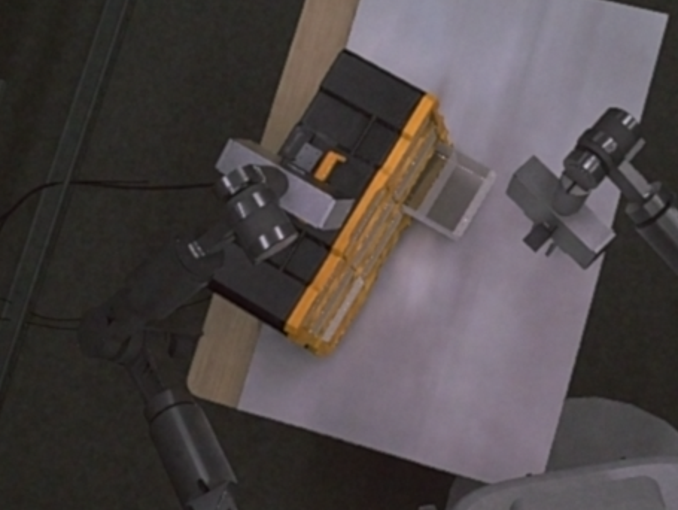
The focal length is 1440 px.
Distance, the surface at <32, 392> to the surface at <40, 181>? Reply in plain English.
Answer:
Best guess: 46 cm.
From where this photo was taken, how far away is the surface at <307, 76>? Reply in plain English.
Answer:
Around 241 cm.
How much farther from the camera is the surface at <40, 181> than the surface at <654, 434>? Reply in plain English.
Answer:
by 57 cm
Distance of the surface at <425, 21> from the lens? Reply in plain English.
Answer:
Roughly 237 cm.
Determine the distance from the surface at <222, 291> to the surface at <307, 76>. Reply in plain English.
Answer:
Straight line: 53 cm.
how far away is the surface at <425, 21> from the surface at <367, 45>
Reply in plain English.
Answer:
Just about 10 cm.
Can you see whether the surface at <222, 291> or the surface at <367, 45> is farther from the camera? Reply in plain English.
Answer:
The surface at <367, 45> sits farther back.
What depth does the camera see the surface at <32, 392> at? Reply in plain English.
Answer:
About 305 cm.
